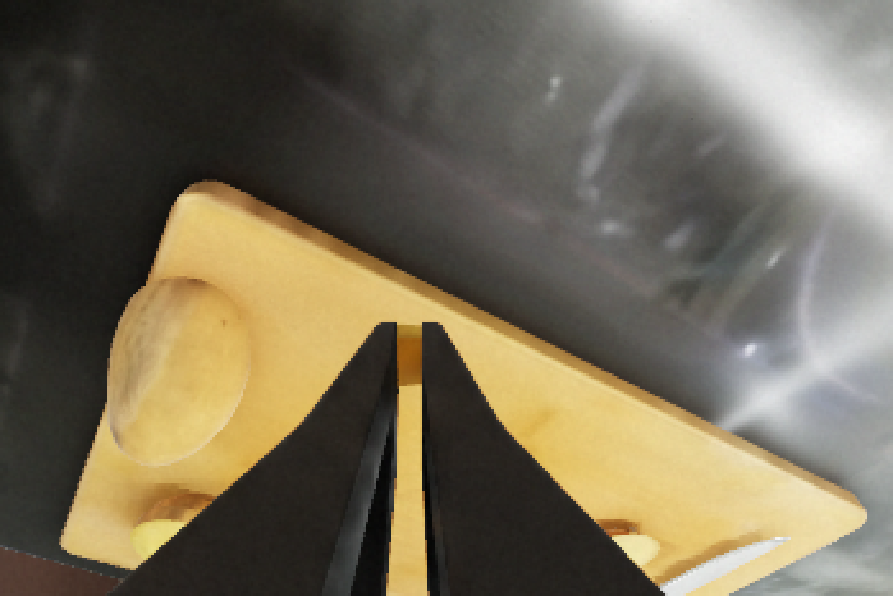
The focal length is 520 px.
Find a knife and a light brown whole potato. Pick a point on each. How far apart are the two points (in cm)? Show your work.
Knife: pixel (758, 548), depth ≈ 24.8 cm
Light brown whole potato: pixel (170, 354), depth ≈ 15.8 cm
Gap across the image ≈ 25.9 cm
Depth gap = 24.8 − 15.8 = 9.0 cm
Distance = √(gap across the image² + depth gap²) = √(25.9² + 9.0²) = 27.4 cm
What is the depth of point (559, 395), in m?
0.199
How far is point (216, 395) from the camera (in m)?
0.169
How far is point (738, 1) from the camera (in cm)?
13.1
